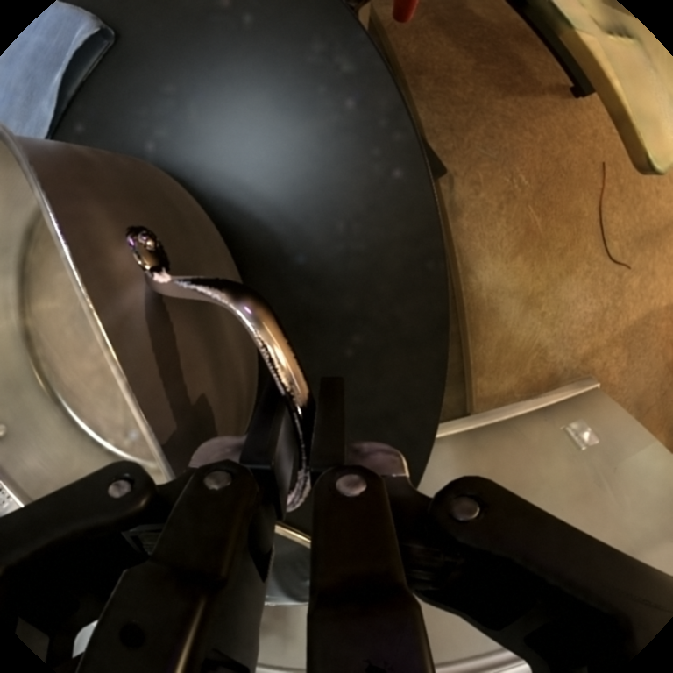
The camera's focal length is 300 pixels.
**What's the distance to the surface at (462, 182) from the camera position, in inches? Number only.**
30

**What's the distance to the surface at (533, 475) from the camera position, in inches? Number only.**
27

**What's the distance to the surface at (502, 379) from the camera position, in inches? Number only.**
38

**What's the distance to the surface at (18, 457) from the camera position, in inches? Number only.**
5

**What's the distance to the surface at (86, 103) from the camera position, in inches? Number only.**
4

